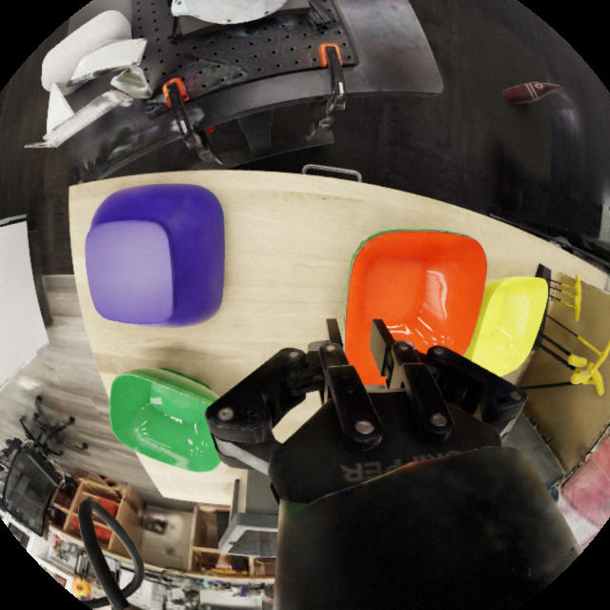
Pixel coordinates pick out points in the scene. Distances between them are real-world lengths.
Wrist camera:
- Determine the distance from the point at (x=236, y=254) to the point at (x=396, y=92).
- 0.341 m.
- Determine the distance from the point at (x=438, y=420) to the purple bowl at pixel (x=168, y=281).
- 0.253 m.
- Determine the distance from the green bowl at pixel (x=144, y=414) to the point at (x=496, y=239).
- 0.706 m.
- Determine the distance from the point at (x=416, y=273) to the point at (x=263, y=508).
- 0.490 m.
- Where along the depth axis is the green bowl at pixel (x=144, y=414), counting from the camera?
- 0.371 m.
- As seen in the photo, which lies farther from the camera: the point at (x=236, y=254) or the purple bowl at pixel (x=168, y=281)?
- The point at (x=236, y=254).
